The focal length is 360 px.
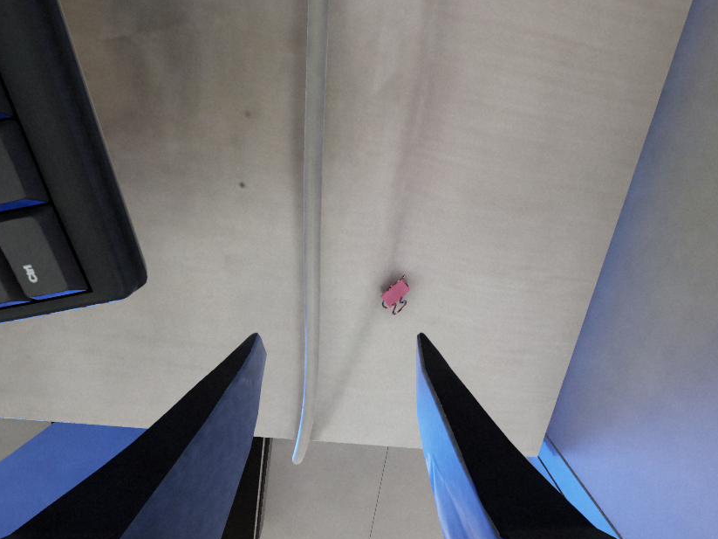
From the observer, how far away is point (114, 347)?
8.26 inches

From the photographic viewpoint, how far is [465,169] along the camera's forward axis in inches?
7.30

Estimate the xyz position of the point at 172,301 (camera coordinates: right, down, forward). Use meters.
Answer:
(-0.101, 0.018, 0.203)

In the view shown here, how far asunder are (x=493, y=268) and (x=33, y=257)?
0.194 meters

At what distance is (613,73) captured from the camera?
0.570 ft

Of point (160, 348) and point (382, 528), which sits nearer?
point (160, 348)

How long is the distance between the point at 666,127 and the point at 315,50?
0.181 meters

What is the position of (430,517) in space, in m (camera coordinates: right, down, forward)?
(0.254, 0.865, 1.211)

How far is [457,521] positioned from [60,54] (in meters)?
0.156

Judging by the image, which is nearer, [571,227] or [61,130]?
[61,130]

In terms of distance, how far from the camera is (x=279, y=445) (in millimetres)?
1122

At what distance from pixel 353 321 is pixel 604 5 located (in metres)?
0.201

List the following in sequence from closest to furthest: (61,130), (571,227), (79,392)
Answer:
(61,130)
(571,227)
(79,392)

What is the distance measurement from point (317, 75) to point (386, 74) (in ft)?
0.207

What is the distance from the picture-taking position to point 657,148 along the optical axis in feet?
0.589

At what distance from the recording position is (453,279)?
0.659 ft

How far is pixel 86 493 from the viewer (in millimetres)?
62

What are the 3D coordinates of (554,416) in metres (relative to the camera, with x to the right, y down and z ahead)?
(0.136, 0.102, 0.236)

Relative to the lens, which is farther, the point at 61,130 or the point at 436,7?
the point at 436,7

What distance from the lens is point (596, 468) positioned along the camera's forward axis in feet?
0.632

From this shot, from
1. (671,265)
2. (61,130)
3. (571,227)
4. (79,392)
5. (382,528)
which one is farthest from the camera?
(382,528)

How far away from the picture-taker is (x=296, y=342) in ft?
0.690

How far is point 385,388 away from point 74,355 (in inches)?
6.97
